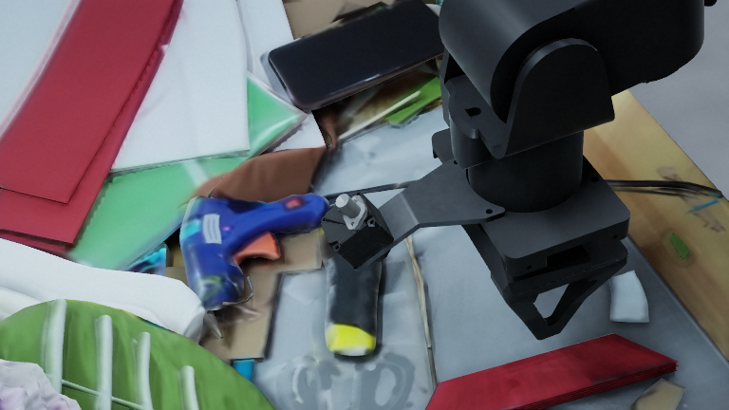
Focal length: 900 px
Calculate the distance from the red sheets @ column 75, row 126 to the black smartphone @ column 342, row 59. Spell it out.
two hundred thirty millimetres
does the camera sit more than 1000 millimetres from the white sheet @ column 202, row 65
no
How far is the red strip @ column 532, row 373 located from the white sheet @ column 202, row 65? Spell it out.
three hundred ninety-one millimetres
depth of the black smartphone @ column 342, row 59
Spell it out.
seven hundred seventy-seven millimetres
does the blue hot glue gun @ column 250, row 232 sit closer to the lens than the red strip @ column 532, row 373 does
no
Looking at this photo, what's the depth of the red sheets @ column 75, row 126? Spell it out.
seven hundred forty-two millimetres
